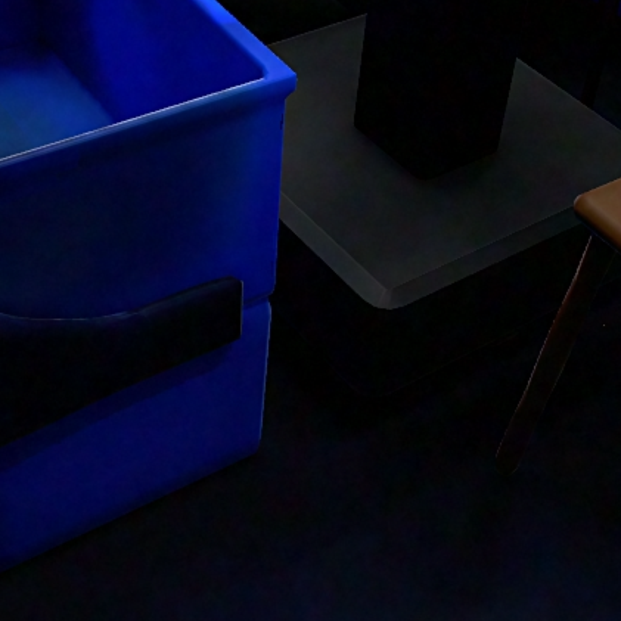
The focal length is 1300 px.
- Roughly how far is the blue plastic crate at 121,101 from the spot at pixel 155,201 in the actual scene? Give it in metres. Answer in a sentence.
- Taking depth into account, the blue plastic crate at 121,101 and the spot at pixel 155,201 are 0.41 meters apart.
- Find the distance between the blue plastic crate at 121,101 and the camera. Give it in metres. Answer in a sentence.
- In camera coordinates, the blue plastic crate at 121,101 has a depth of 1.70 meters.
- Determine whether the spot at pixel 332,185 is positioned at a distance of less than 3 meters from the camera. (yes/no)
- Yes.
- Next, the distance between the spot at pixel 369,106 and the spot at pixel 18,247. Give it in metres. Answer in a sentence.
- The real-world distance between the spot at pixel 369,106 and the spot at pixel 18,247 is approximately 0.70 meters.
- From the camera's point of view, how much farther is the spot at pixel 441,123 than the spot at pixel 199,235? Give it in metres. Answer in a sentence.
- The spot at pixel 441,123 is farther from the camera than the spot at pixel 199,235 by 0.32 meters.
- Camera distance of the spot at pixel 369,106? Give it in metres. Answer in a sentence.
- The spot at pixel 369,106 is at a depth of 1.82 meters.
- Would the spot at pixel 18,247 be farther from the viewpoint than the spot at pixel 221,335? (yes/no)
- No.
